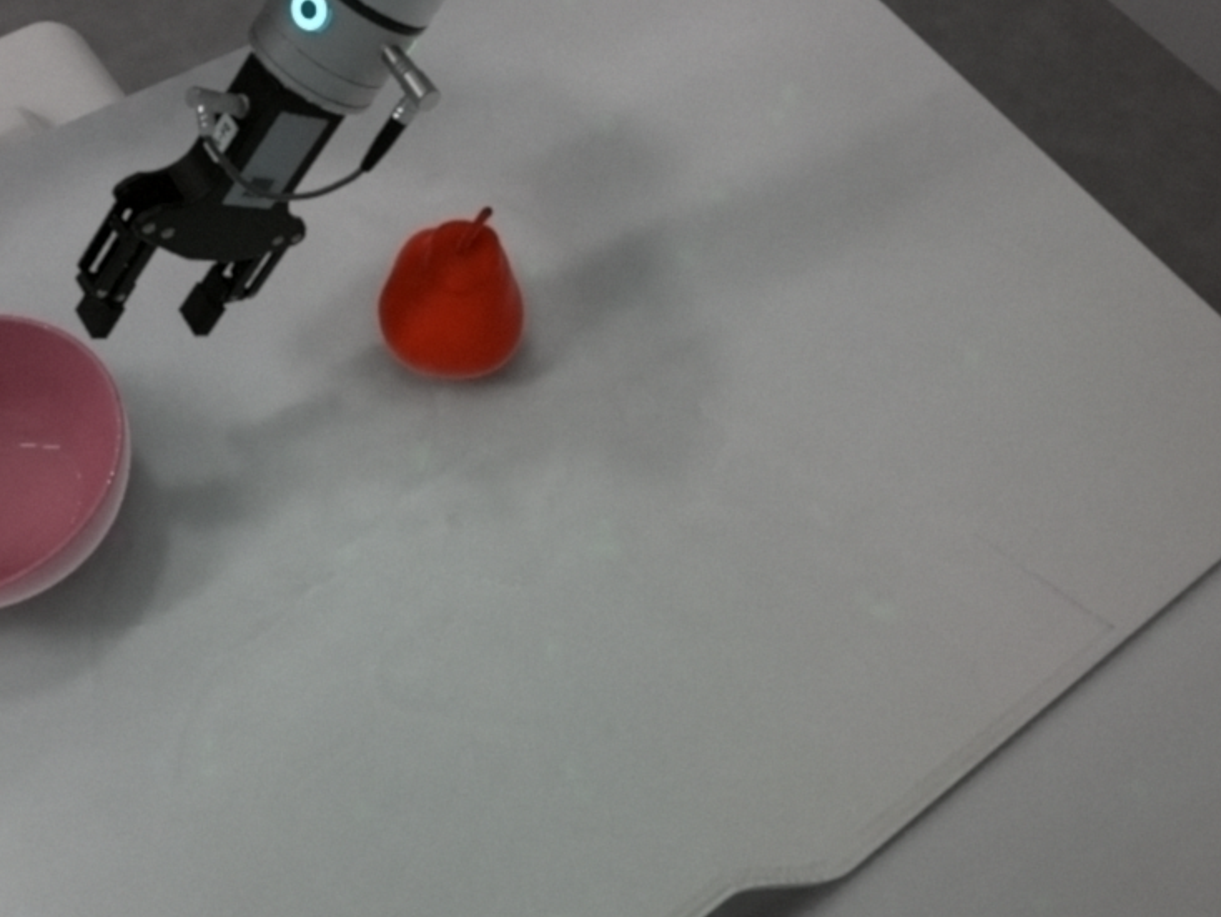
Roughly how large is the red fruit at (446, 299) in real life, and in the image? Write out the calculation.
Actual size: about 8.3 cm
Endpoints: (422, 230), (473, 376)
Size in pixels = sqrt((473 - 422)^2 + (376 - 230)^2) = 155 px
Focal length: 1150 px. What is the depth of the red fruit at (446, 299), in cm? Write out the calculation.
Distance from the camera = focal length * actual size / size in pixels = 1150 * 8.3 / 155 = 61.6 cm
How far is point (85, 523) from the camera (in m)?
0.515
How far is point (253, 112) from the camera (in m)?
0.459
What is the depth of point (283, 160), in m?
0.486
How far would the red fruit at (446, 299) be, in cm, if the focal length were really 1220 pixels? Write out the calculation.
Distance from the camera = focal length * actual size / size in pixels = 1220 * 8.3 / 155 = 65.3 cm
